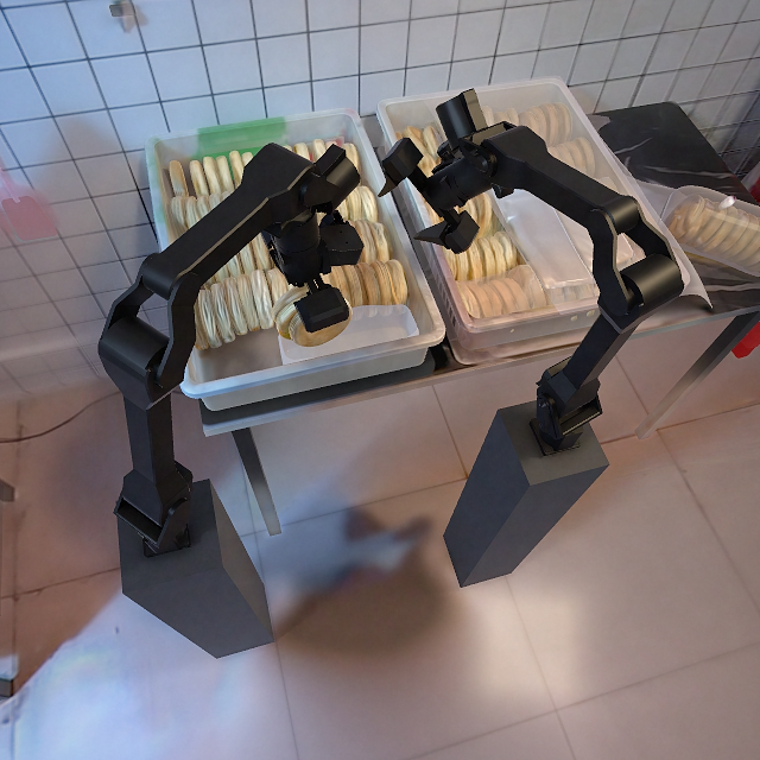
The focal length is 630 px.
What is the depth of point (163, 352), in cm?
62.3
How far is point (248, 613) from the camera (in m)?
1.19
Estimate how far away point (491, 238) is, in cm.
112.9
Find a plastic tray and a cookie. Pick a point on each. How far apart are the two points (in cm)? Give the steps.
Plastic tray: pixel (468, 334), depth ~ 105.3 cm
Cookie: pixel (225, 320), depth ~ 102.3 cm
Gap across the image ~ 40.3 cm
Depth gap = 105.3 - 102.3 = 3.0 cm
Total distance = sqrt(gap across the image**2 + depth gap**2) = sqrt(40.3**2 + 3.0**2) = 40.4 cm
